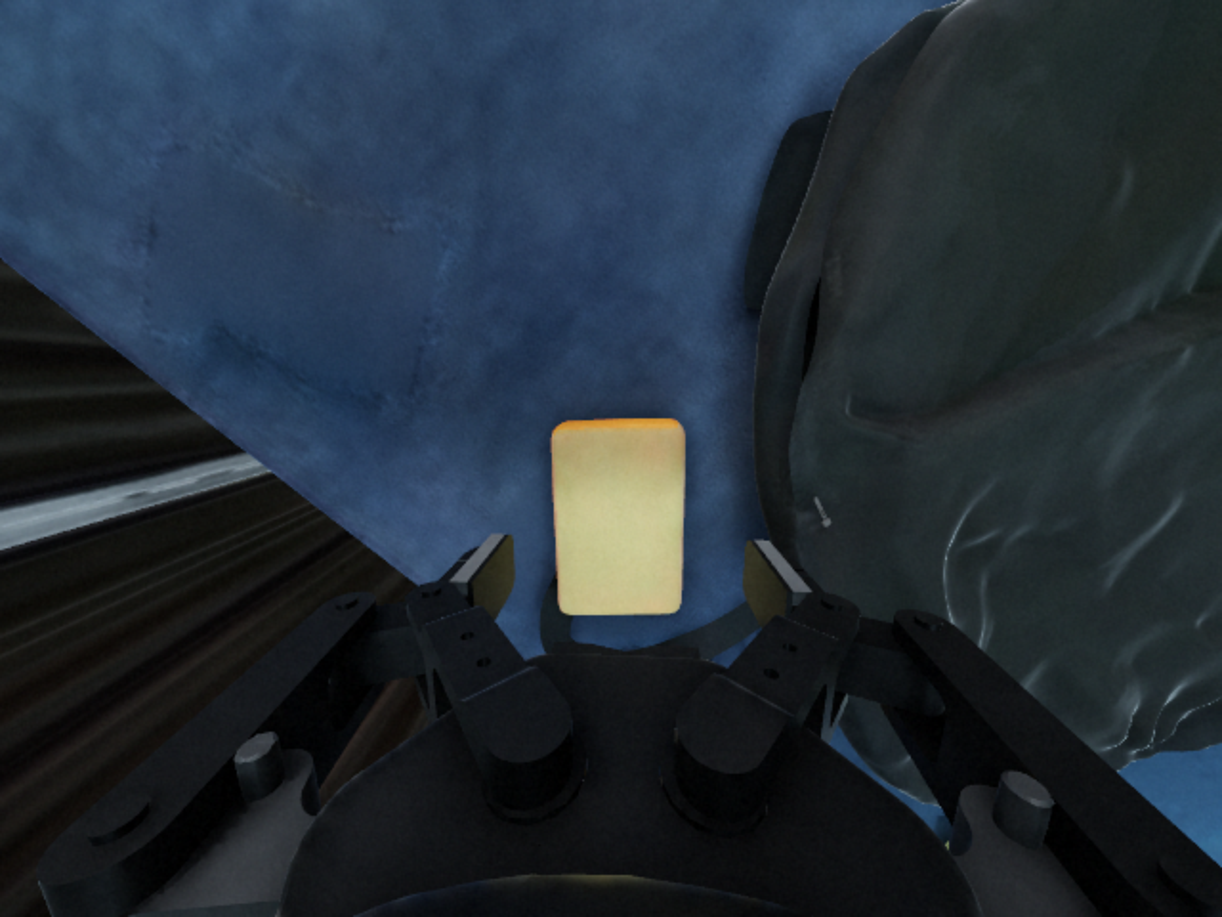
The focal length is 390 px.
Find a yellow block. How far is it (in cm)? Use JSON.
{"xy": [646, 470], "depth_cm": 19.9}
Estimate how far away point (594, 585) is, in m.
0.213
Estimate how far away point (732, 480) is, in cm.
22.8
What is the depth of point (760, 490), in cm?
19.4
